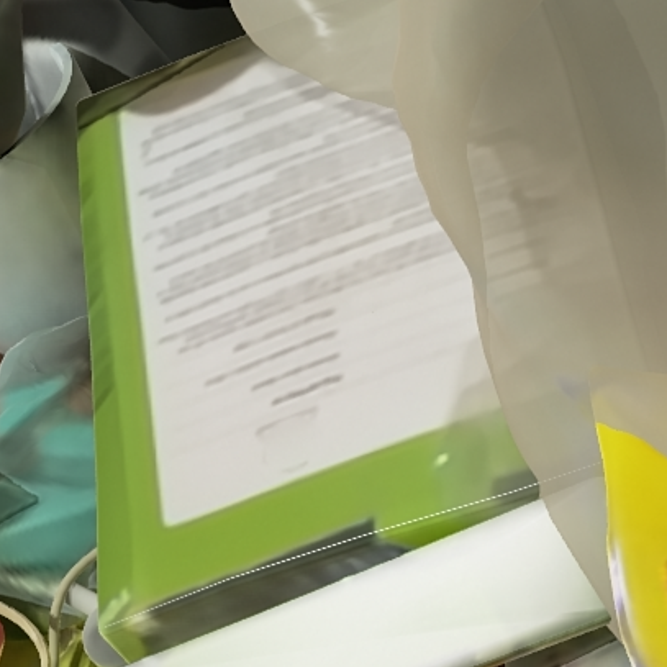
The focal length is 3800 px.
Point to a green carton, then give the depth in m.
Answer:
(328,441), 0.754 m

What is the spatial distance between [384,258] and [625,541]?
0.361 ft

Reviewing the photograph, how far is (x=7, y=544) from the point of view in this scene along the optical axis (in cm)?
81.6

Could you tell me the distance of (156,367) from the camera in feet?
2.588

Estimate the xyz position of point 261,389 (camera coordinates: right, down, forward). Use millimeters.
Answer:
(-15, 11, 771)

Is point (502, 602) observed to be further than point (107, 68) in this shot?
No

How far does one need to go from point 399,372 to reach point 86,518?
9.5 cm

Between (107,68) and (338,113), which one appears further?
(107,68)

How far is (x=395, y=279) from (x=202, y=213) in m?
0.055

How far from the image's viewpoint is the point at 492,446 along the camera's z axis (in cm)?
73.4

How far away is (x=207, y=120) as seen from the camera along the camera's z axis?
82.1cm

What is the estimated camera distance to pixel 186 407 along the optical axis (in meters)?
0.778

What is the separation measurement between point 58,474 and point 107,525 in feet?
0.191

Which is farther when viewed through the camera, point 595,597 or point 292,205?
point 292,205

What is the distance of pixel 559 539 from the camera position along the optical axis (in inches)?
28.39

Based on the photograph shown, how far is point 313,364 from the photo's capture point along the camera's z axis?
768mm

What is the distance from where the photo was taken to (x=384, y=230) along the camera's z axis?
2.566 ft

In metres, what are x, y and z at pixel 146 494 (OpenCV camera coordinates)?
(-0.038, 0.033, 0.770)
